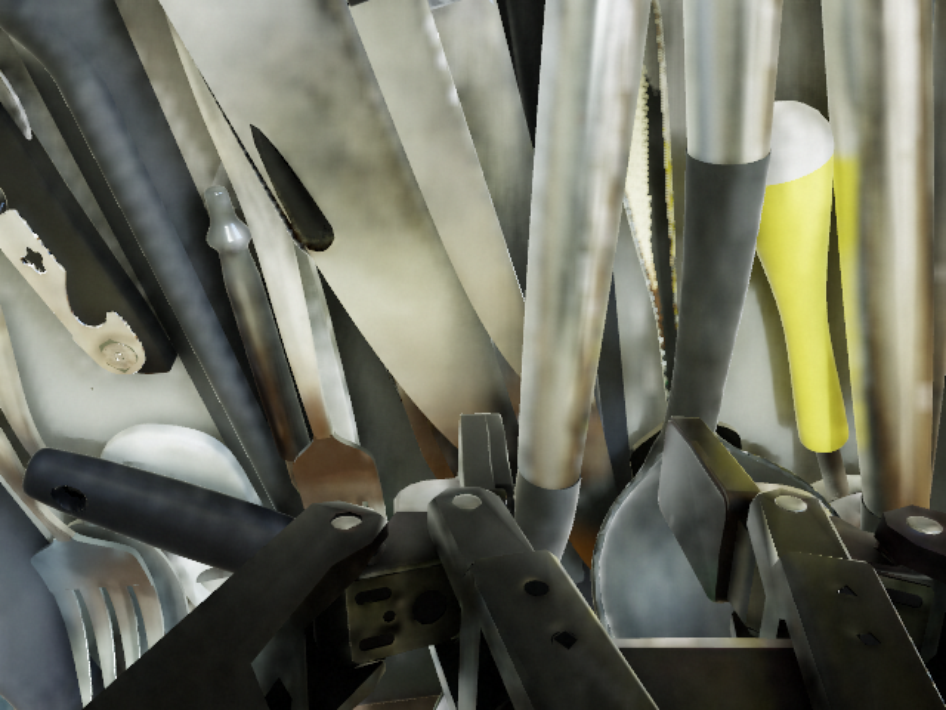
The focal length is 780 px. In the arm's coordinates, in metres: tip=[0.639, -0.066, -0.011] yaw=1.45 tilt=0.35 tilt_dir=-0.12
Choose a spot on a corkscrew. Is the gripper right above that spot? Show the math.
Corkscrew: pixel (58, 266)
Spot straight below the gripper: (565, 384)
Gap right in the image ≈ -0.133 m
Gap up in the image ≈ 0.006 m
Image right, in the arm's axes = (cos(yaw), sin(yaw)) = (cos(1.45), sin(1.45)) = (0.121, 0.993)
Image up, in the arm's axes = (-sin(yaw), cos(yaw)) = (-0.993, 0.121)
Move = gap right × image right + gap up × image up = -0.133 × (0.121, 0.993) + 0.006 × (-0.993, 0.121) = (-0.022, -0.131) m
New position = tip + move = (0.639, -0.066) + (-0.022, -0.131) = (0.617, -0.197) m
Length of the move = √((-0.022)² + (-0.131)²) = 0.133 m
Lined up (within 0.02 m)? 0.133 ≥ 0.02, so no
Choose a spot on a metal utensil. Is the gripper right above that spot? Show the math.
Metal utensil: pixel (237, 283)
Spot straight below the gripper: (565, 384)
Gap right in the image ≈ -0.086 m
Gap up in the image ≈ 0.003 m
Image right, in the arm's axes = (cos(yaw), sin(yaw)) = (cos(1.45), sin(1.45)) = (0.121, 0.993)
Image up, in the arm's axes = (-sin(yaw), cos(yaw)) = (-0.993, 0.121)
Move = gap right × image right + gap up × image up = -0.086 × (0.121, 0.993) + 0.003 × (-0.993, 0.121) = (-0.013, -0.085) m
New position = tip + move = (0.639, -0.066) + (-0.013, -0.085) = (0.626, -0.151) m
Length of the move = √((-0.013)² + (-0.085)²) = 0.086 m
Lined up (within 0.02 m)? 0.086 ≥ 0.02, so no
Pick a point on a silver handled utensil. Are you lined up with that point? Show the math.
Silver handled utensil: pixel (887, 380)
Spot straight below the gripper: (565, 384)
Gap right in the image ≈ 0.085 m
Gap up in the image ≈ -0.003 m
Image right, in the arm's axes = (cos(yaw), sin(yaw)) = (cos(1.45), sin(1.45)) = (0.121, 0.993)
Image up, in the arm's axes = (-sin(yaw), cos(yaw)) = (-0.993, 0.121)
Move = gap right × image right + gap up × image up = 0.085 × (0.121, 0.993) + (-0.003) × (-0.993, 0.121) = (0.013, 0.084) m
New position = tip + move = (0.639, -0.066) + (0.013, 0.084) = (0.652, 0.018) m
Length of the move = √(0.013² + 0.084²) = 0.085 m
Lined up (within 0.02 m)? 0.085 ≥ 0.02, so no
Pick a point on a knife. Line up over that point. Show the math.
Knife: pixel (401, 49)
Spot straight below the gripper: (565, 384)
Gap right in the image ≈ -0.041 m
Gap up in the image ≈ 0.069 m
Image right, in the arm's axes = (cos(yaw), sin(yaw)) = (cos(1.45), sin(1.45)) = (0.121, 0.993)
Image up, in the arm's axes = (-sin(yaw), cos(yaw)) = (-0.993, 0.121)
Move = gap right × image right + gap up × image up = -0.041 × (0.121, 0.993) + 0.069 × (-0.993, 0.121) = (-0.073, -0.032) m
New position = tip + move = (0.639, -0.066) + (-0.073, -0.032) = (0.566, -0.098) m
Length of the move = √((-0.073)² + (-0.032)²) = 0.080 m
Lined up before moving (within 0.02 m)? 0.080 ≥ 0.02, so no
